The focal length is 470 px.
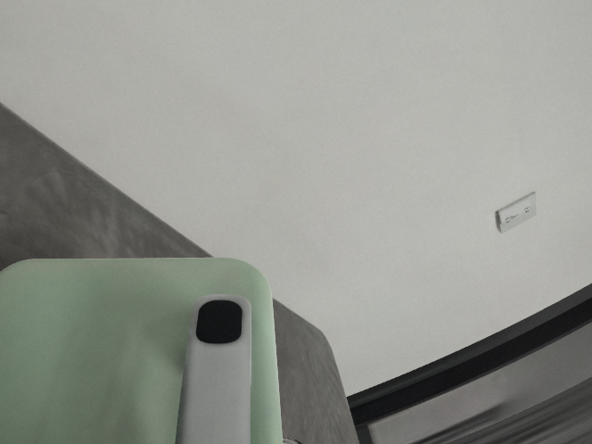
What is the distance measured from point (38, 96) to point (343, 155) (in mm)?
405

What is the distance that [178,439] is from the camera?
12.6 cm

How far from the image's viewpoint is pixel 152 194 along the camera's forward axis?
0.621m

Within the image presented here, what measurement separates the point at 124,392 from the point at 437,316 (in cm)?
116.8

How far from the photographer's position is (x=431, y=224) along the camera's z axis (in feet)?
2.801

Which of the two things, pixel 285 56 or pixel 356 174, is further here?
pixel 356 174

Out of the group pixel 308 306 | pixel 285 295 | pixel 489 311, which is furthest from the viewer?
pixel 489 311

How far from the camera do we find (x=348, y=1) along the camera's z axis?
46.7cm

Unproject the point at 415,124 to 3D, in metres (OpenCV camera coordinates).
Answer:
(0.168, -0.137, 0.640)

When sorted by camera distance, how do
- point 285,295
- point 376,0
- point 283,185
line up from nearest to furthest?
1. point 376,0
2. point 283,185
3. point 285,295

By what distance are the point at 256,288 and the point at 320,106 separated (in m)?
0.386

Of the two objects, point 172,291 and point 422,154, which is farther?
point 422,154

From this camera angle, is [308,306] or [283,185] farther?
[308,306]

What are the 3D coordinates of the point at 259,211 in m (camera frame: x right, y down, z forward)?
(-0.055, -0.015, 0.706)

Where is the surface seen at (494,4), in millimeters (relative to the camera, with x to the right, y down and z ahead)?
(247, -266, 505)

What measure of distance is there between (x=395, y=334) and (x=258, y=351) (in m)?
1.124

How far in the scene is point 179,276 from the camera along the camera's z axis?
23.9cm

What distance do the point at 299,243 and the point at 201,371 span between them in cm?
65.3

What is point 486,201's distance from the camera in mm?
842

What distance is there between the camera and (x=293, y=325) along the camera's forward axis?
936 mm

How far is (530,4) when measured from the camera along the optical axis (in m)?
0.513

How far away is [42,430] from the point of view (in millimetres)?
157

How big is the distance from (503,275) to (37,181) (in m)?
1.078
